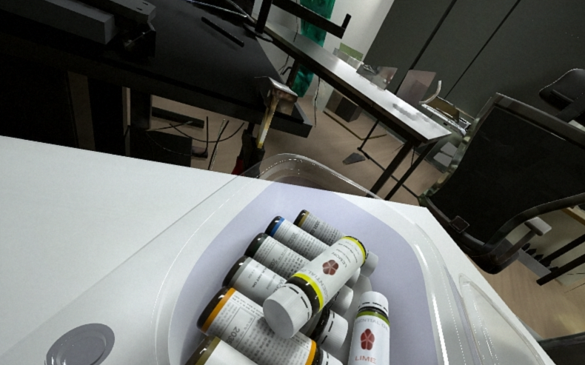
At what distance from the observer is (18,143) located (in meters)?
0.189

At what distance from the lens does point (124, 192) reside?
0.186m

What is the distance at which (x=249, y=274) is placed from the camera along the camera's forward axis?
0.449 feet

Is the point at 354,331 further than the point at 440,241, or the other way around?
the point at 440,241

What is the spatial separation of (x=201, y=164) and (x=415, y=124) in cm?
119.7

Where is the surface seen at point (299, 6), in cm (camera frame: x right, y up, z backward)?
(3.5, 51.7, -72.6)

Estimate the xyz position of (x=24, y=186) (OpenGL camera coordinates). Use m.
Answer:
(-0.158, -0.004, -0.166)

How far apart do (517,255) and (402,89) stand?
3.449ft

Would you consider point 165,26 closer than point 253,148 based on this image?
No

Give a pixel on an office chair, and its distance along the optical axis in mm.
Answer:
[497, 148], 867 mm

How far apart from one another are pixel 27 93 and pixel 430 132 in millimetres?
1325

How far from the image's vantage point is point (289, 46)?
1.399 m

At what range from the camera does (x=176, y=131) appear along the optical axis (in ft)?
5.184

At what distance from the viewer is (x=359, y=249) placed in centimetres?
15.1

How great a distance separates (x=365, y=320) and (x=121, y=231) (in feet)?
0.546

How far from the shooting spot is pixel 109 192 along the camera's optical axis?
7.16 inches

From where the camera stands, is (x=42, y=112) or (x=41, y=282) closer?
(x=41, y=282)

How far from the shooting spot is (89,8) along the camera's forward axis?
0.279 metres
